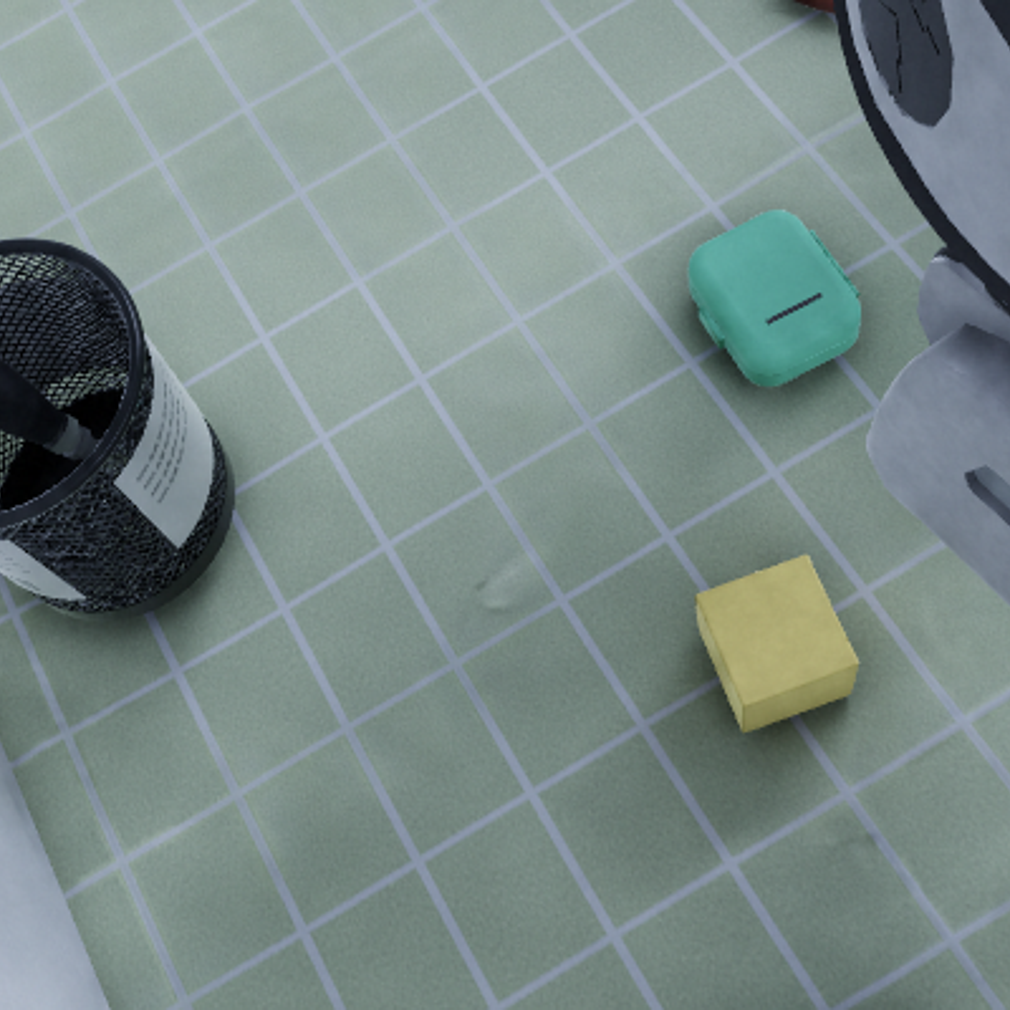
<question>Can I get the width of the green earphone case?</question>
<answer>45 mm</answer>
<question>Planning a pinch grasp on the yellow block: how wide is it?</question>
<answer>39 mm</answer>
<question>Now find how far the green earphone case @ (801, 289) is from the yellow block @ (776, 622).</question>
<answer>116 mm</answer>
